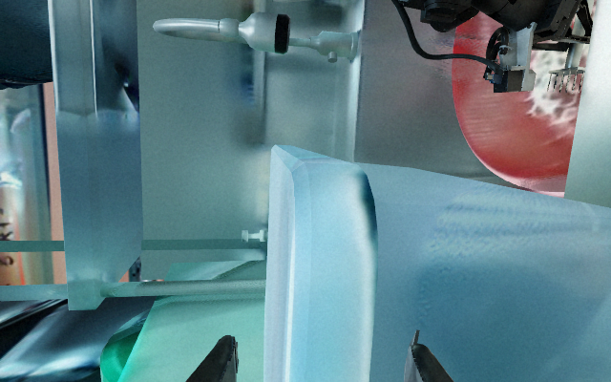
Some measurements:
nearest to cam (the tap at <255, 31>|the spiked metal utensil at <573, 65>) - the tap
farther from camera (point <542, 358> vs point <580, 56>) - point <580, 56>
point <429, 378> distance to camera - 7.7 cm
point <590, 259> z-depth - 13.6 cm
point <562, 64> depth (from camera) - 59.7 cm
